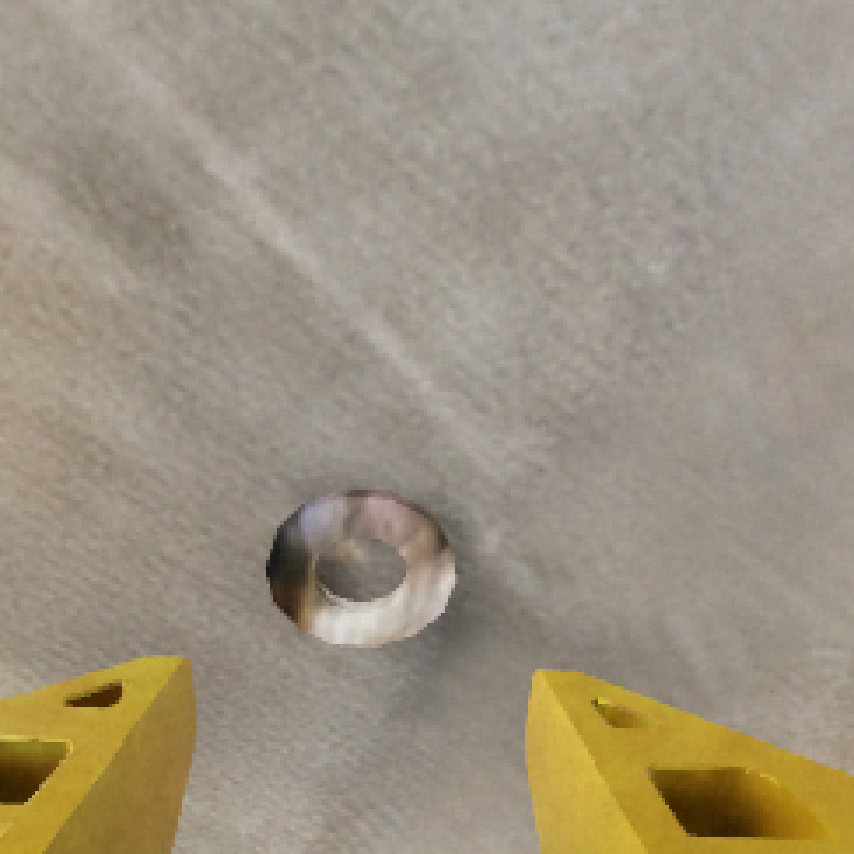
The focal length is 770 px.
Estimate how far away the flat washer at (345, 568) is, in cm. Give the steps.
True size ≈ 2.6 cm
Opposite edges: (266, 568), (455, 568)
Apparent size = 455 - 266 = 189 px
Distance = focal length * true size / apparent size = 770 * 2.6 / 189 = 10.6 cm
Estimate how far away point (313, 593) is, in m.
0.11
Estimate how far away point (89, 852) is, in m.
0.06
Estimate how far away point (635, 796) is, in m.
0.06
